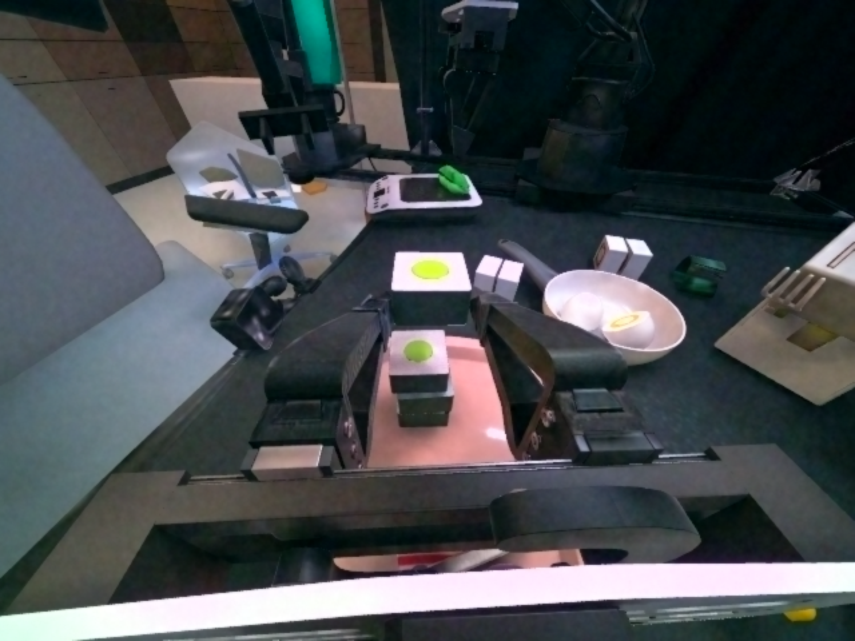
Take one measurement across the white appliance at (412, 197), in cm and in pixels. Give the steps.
Physical size ≈ 18.6 cm
Endpoints: (367, 199), (479, 195)
Apparent size = √((479 - 367)² + (199 - 195)²) = 112 px
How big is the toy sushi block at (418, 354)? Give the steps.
Physical size ≈ 4.1 cm
Endpoints: (418, 330), (418, 392)
Apparent size = 392 - 330 = 62 px
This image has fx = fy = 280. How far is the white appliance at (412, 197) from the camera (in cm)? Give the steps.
Distance = focal length × physical size / apparent size = 280 × 18.6 / 112 = 46.5 cm
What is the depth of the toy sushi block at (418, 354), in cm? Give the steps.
Distance = focal length × physical size / apparent size = 280 × 4.1 / 62 = 18.5 cm
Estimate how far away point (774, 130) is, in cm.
51.5
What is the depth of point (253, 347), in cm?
25.7
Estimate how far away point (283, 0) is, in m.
0.443
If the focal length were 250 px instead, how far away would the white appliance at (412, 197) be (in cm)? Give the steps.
Distance = focal length × physical size / apparent size = 250 × 18.6 / 112 = 41.5 cm
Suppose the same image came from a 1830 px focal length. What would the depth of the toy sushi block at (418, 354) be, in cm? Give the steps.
Distance = focal length × physical size / apparent size = 1830 × 4.1 / 62 = 121.0 cm
